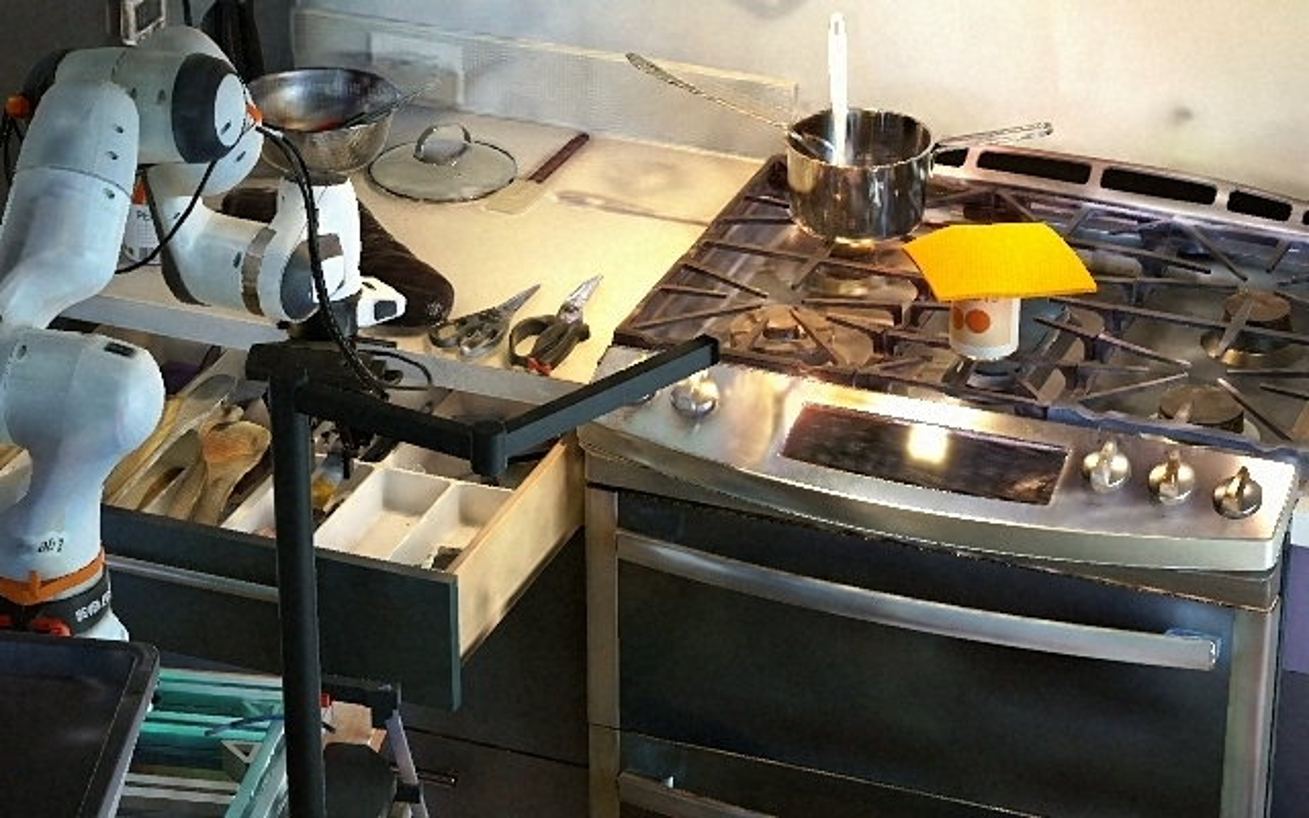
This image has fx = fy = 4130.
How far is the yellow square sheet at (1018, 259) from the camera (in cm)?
438.3
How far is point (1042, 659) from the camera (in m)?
4.33
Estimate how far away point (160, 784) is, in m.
3.80
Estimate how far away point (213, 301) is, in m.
4.29
